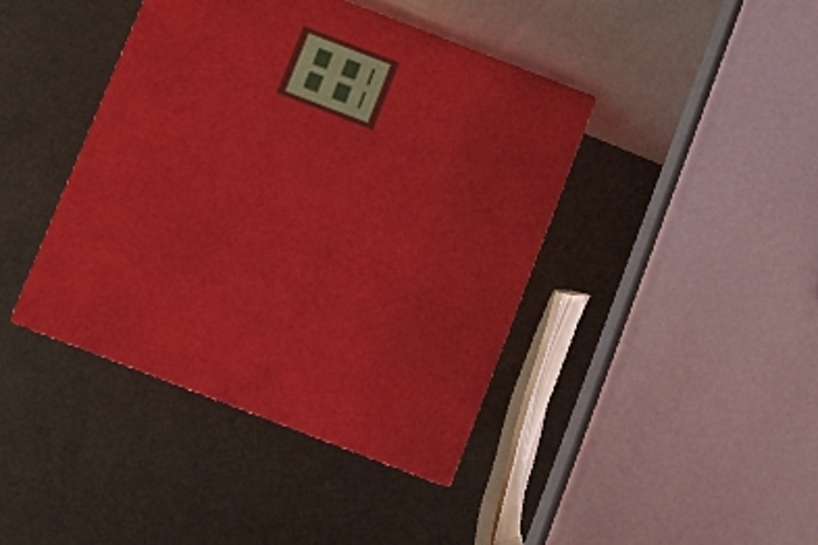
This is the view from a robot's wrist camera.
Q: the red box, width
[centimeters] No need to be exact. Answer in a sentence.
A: I'd estimate 31 cm.
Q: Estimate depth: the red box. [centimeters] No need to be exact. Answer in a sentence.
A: The camera is 87 cm from the red box.
